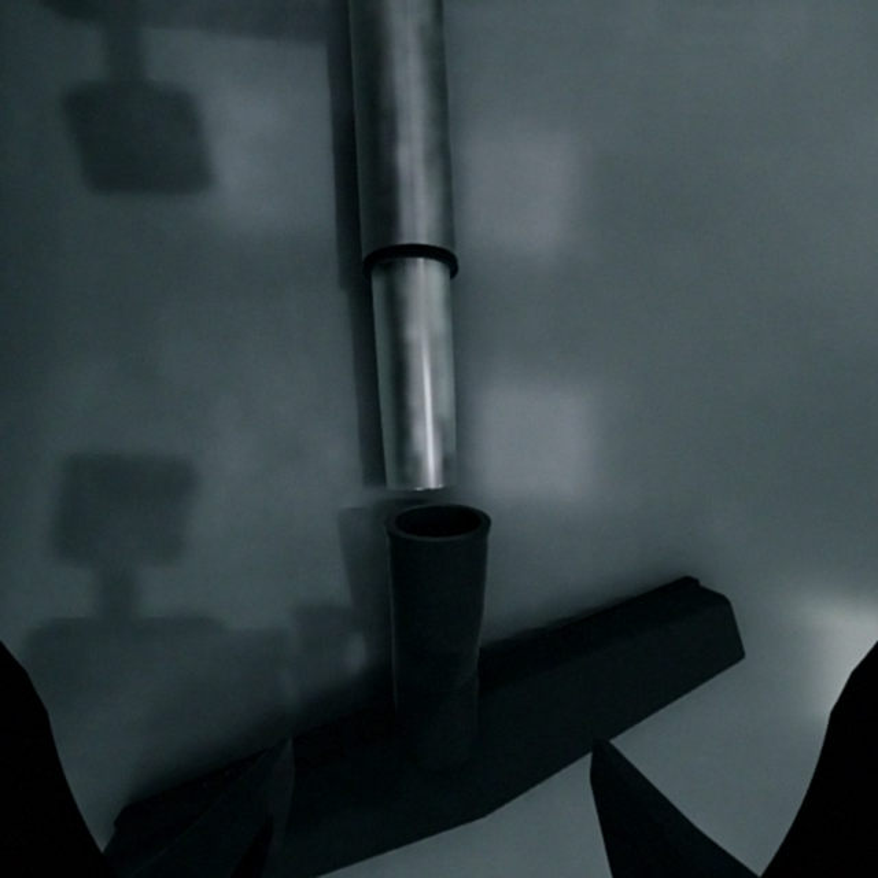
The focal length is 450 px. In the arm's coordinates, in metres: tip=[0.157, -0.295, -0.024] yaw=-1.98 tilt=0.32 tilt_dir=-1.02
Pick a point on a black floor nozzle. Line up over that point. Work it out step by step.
Black floor nozzle: at (439, 715)
Where the gripper would land: (415, 662)
Gap right in the image ≈ 0.010 m
Gap up in the image ≈ -0.022 m
Image right, in the arm's axes = (cos(yaw), sin(yaw)) = (cos(-1.98), sin(-1.98)) = (-0.398, -0.917)
Image up, in the arm's axes = (-sin(yaw), cos(yaw)) = (0.917, -0.398)
Move = gap right * image right + gap up * image up = 0.010 * (-0.398, -0.917) + (-0.022) * (0.917, -0.398) = (-0.024, 0.000) m
New position = tip + move = (0.157, -0.295) + (-0.024, 0.000) = (0.133, -0.295) m
Distance to move = sqrt((-0.024)^2 + 0.000^2) = 0.024 m
Lined up already (within 0.02 m)? 0.024 >= 0.02, so no
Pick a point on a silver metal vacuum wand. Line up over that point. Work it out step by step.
Silver metal vacuum wand: at (413, 150)
Where the gripper would land: (415, 662)
Gap right in the image ≈ 0.000 m
Gap up in the image ≈ 0.192 m
Image right, in the arm's axes = (cos(yaw), sin(yaw)) = (cos(-1.98), sin(-1.98)) = (-0.398, -0.917)
Image up, in the arm's axes = (-sin(yaw), cos(yaw)) = (0.917, -0.398)
Move = gap right * image right + gap up * image up = 0.000 * (-0.398, -0.917) + 0.192 * (0.917, -0.398) = (0.176, -0.076) m
New position = tip + move = (0.157, -0.295) + (0.176, -0.076) = (0.333, -0.371) m
Distance to move = sqrt(0.176^2 + (-0.076)^2) = 0.192 m
Lined up already (within 0.02 m)? 0.192 >= 0.02, so no
